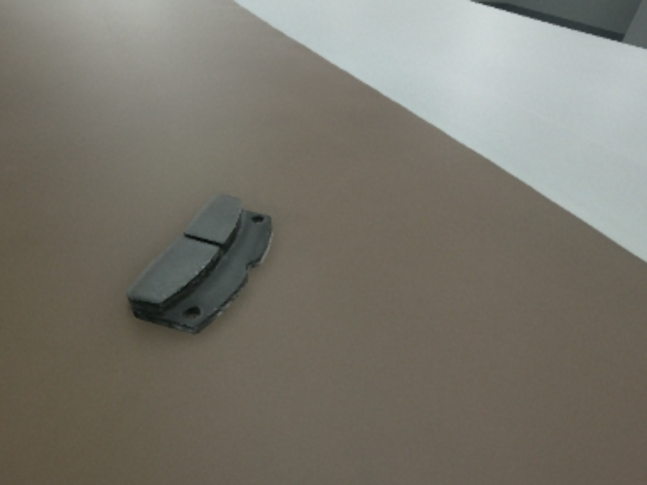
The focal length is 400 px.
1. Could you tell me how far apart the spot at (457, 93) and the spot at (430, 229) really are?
0.292 metres
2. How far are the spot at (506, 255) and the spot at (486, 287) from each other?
0.035 metres
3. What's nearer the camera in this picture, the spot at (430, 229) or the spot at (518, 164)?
The spot at (430, 229)
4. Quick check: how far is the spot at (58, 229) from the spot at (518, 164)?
0.332 metres
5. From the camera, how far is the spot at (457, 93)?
0.463 metres
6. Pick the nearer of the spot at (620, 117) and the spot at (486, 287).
The spot at (486, 287)
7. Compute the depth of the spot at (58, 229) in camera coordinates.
0.224 metres
